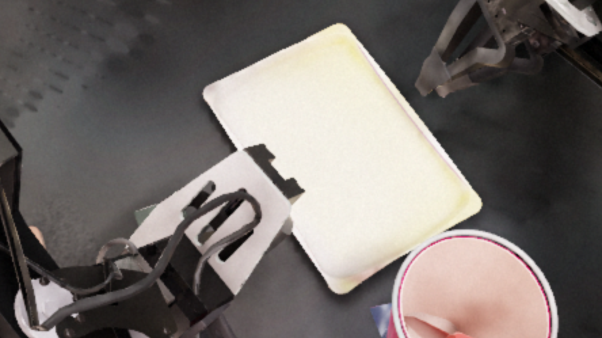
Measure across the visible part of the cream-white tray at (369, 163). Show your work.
Physical size ≈ 20.3 cm
Opposite edges: (278, 51), (409, 251)
Size in the image = √((409 - 278)² + (251 - 51)²) = 239 px
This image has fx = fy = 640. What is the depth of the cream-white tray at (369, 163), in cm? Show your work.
Distance = focal length · physical size / size in the image = 640 · 20.3 / 239 = 54.4 cm
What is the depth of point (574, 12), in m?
0.420
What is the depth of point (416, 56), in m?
0.556
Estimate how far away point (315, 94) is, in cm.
53.5
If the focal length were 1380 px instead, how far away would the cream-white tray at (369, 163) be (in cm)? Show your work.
Distance = focal length · physical size / size in the image = 1380 · 20.3 / 239 = 117.2 cm
